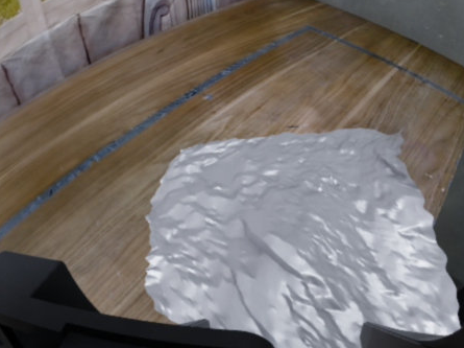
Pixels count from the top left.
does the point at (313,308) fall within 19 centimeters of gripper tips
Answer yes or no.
yes
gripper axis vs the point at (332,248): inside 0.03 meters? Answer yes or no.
no
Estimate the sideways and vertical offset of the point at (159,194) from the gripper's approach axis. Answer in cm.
left 13.2 centimeters, down 2.3 centimeters
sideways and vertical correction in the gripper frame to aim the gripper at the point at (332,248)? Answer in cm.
right 3.8 centimeters, down 4.2 centimeters
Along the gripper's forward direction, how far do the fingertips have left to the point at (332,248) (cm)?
12.5 centimeters
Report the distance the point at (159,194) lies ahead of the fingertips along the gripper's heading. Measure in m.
0.183 meters
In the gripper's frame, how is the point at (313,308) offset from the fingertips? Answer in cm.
right 2.1 centimeters, down 6.8 centimeters, forward 7.9 centimeters
